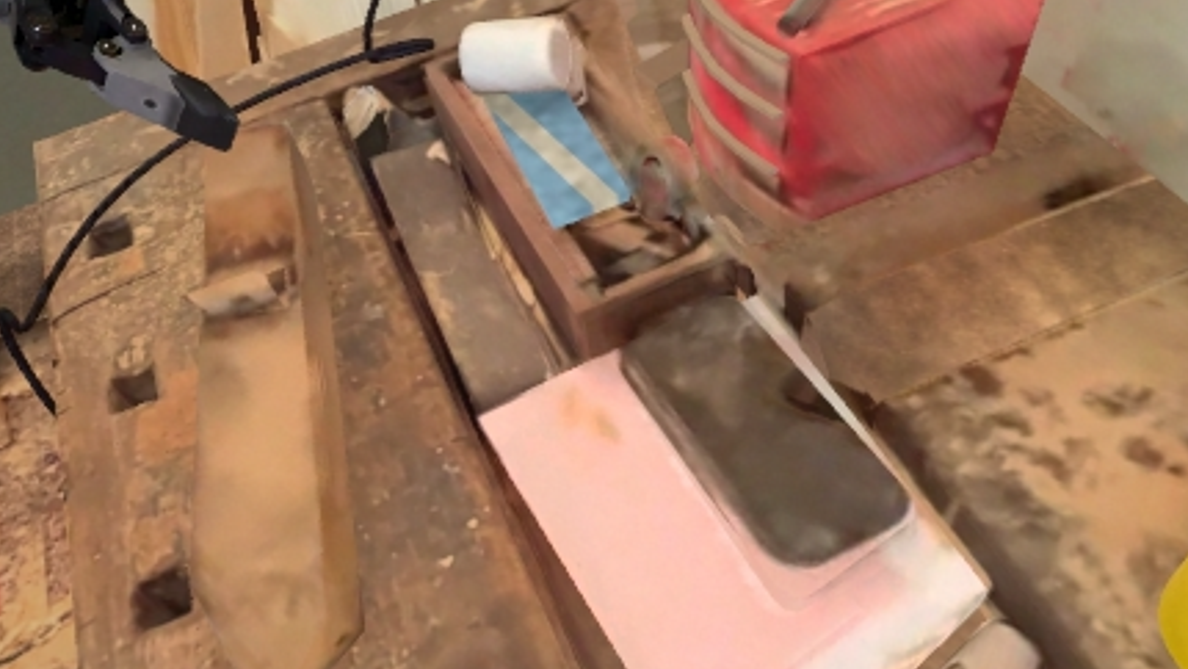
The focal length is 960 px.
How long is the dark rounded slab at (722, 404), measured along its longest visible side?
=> Around 6.8 in
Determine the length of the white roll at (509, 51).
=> Around 3.2 in
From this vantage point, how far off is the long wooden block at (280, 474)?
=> Around 18.7 in
